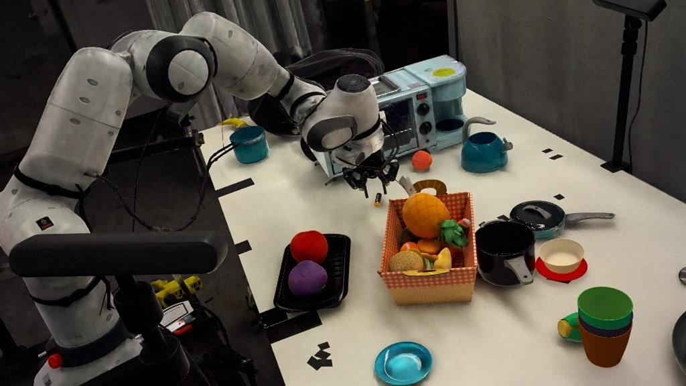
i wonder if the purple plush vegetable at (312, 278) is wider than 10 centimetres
no
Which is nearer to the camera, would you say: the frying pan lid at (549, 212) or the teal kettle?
the frying pan lid
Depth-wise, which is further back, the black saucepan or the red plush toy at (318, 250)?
the red plush toy
